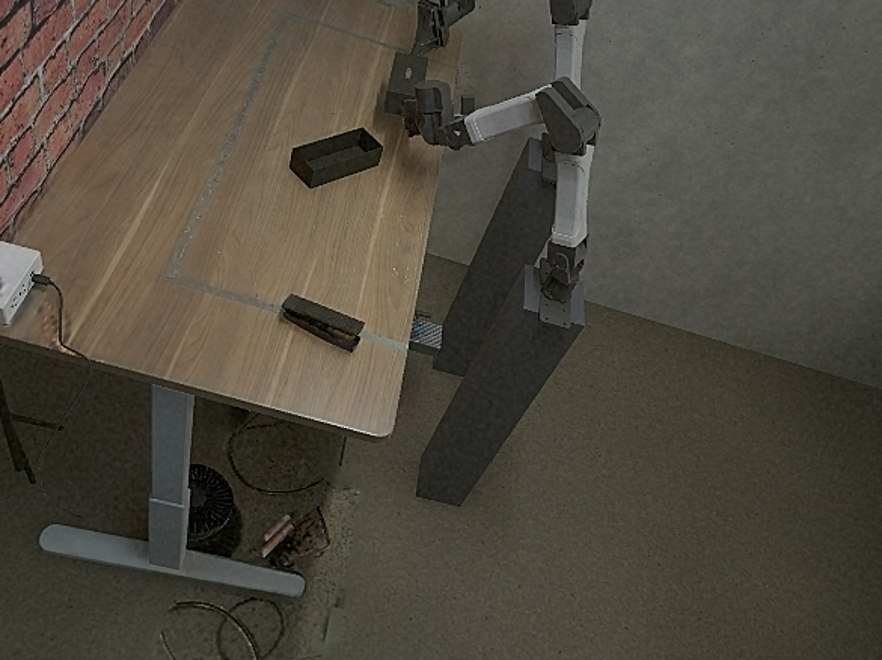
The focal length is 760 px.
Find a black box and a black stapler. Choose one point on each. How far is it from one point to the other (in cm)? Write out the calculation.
Black box: pixel (338, 149), depth: about 173.9 cm
Black stapler: pixel (344, 332), depth: about 136.2 cm
Difference across the image: about 44.5 cm
Depth difference = 173.9 - 136.2 = 37.7 cm
Distance = sqrt(difference across the image^2 + depth difference^2) = sqrt(44.5^2 + 37.7^2) = 58.3 cm
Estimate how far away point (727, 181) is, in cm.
252.6
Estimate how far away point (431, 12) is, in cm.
180.7
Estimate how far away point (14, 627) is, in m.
1.77
